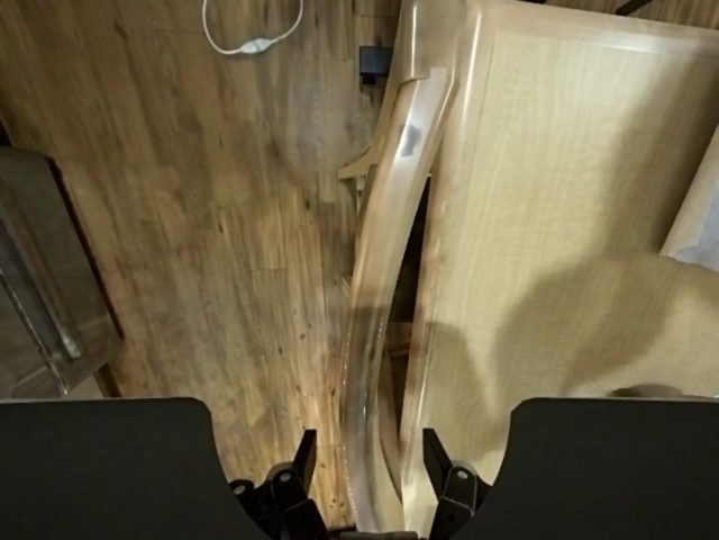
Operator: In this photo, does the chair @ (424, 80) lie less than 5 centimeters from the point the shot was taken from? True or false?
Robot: False.
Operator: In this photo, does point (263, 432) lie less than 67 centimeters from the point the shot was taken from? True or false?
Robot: False.
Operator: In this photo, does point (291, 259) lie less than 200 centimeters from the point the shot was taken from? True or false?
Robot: True.
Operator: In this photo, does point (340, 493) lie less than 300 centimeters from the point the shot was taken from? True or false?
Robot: True.
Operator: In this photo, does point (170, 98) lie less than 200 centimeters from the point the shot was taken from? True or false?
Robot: True.
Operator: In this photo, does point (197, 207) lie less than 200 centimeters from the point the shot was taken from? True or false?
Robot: True.
